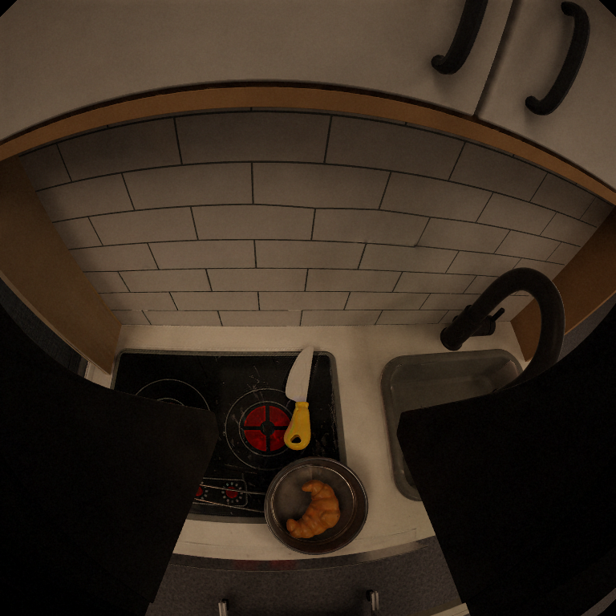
point-to-point distance the croissant at (315, 521)–the knife at (297, 370): 16.7 centimetres
depth to the croissant at (315, 521): 22.3 centimetres
the surface at (597, 247) range from camera: 22.9 centimetres
the knife at (297, 370) vs the surface at (513, 50) farther: The knife at (297, 370)
camera range to the tap spout at (495, 296): 27.5 centimetres
the surface at (258, 295) vs the surface at (459, 62) closest: The surface at (459, 62)
d(the tap spout at (495, 296), the surface at (597, 247)): 17.3 centimetres
